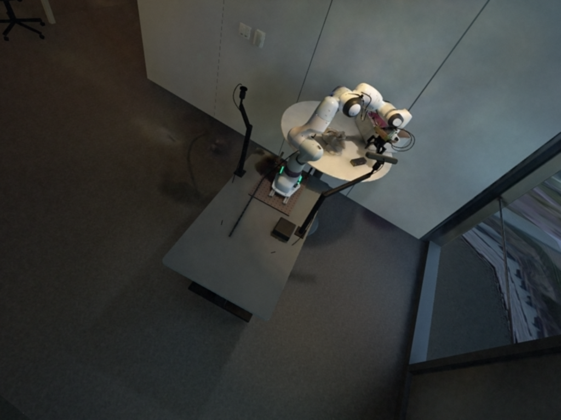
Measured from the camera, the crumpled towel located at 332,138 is 6.5 feet away.
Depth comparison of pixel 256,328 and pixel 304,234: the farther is pixel 256,328.
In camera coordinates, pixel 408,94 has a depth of 7.4 feet.
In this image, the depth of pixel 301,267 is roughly 8.4 feet.
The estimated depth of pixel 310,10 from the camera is 7.3 feet.
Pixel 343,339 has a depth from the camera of 7.4 feet.
